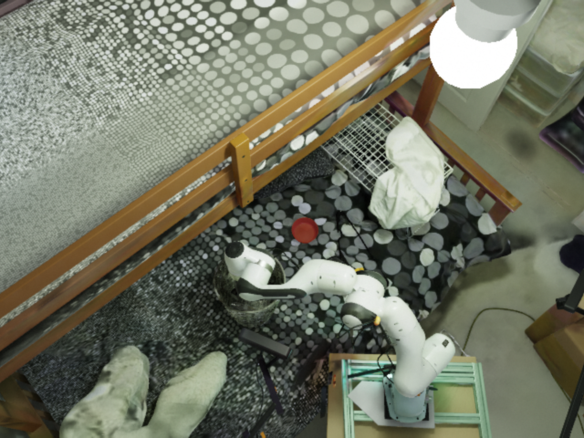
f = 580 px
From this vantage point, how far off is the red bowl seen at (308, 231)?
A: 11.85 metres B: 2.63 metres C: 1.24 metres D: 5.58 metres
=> B: 2.63 metres
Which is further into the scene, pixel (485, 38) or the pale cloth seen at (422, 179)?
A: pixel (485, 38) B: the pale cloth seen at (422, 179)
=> B: the pale cloth seen at (422, 179)
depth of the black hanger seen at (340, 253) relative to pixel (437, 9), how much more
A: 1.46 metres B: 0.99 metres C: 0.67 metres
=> C: 0.67 metres
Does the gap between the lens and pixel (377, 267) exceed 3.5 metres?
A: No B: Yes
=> A: No
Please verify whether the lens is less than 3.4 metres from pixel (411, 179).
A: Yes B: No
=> A: Yes
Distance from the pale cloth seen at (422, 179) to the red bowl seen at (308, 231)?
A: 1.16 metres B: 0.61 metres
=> B: 0.61 metres
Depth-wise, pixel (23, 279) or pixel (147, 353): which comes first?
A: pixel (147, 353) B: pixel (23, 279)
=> B: pixel (23, 279)
